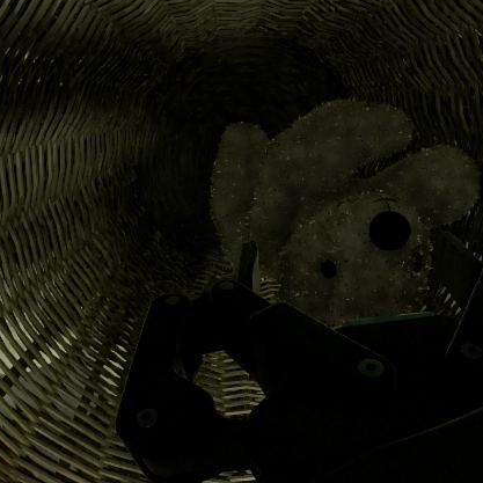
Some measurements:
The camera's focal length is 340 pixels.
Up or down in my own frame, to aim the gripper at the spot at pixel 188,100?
You'd move up.
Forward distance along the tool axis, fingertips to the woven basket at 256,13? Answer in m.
0.063 m forward.
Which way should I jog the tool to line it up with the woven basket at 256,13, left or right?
Going by the photo, left.
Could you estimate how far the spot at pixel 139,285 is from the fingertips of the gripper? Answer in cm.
Roughly 13.4 cm.
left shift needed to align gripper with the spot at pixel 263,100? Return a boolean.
True
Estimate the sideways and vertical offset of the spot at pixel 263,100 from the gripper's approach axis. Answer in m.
Move 0.044 m left and 0.069 m up.
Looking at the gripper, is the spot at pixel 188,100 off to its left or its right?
Going by the photo, left.
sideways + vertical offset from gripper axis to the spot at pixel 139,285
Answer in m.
Go 0.125 m left and 0.041 m down.
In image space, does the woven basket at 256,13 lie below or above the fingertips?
In the frame, the woven basket at 256,13 is above the fingertips.
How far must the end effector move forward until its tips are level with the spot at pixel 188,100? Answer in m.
0.092 m or so.
